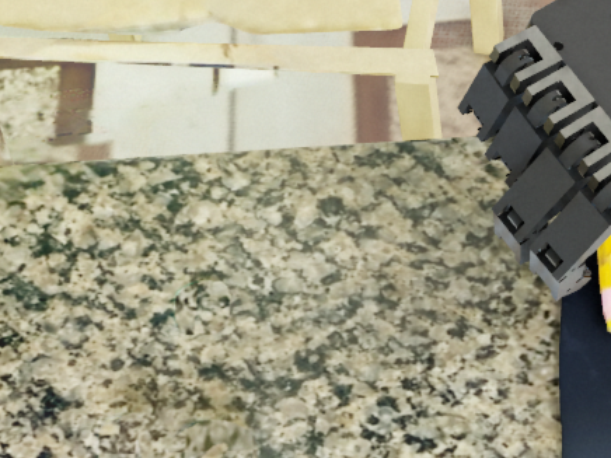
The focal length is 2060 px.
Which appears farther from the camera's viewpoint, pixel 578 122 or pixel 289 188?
pixel 289 188

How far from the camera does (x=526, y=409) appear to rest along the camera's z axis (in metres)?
1.178

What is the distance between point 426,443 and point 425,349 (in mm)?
63

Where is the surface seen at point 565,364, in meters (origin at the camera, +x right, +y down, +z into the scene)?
(0.150, 0.078, 1.187)

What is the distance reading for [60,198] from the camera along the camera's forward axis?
1306 mm

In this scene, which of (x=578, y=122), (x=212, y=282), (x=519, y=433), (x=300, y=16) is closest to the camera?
(x=578, y=122)

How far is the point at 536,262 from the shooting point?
115.3 cm

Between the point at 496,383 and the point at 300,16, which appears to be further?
the point at 300,16

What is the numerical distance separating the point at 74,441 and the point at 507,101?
32.2 centimetres

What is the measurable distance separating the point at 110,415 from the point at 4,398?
0.066m

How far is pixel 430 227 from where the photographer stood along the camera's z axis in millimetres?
1259

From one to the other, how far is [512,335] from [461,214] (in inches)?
3.65

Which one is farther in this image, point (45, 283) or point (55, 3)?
point (55, 3)

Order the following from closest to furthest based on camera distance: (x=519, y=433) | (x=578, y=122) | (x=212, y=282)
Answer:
(x=578, y=122), (x=519, y=433), (x=212, y=282)

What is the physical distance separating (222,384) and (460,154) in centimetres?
21.4

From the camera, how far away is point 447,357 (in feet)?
3.951

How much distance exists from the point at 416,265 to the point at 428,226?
0.096 ft

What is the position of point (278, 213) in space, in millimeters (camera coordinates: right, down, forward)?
(-17, -10, 1279)

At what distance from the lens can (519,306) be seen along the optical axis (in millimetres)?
1219

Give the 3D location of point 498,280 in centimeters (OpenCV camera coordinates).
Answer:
(11.5, 3.1, 123.1)

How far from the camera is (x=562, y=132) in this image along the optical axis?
1.089 meters

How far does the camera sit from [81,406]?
121.6 cm

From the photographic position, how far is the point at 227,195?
1292mm
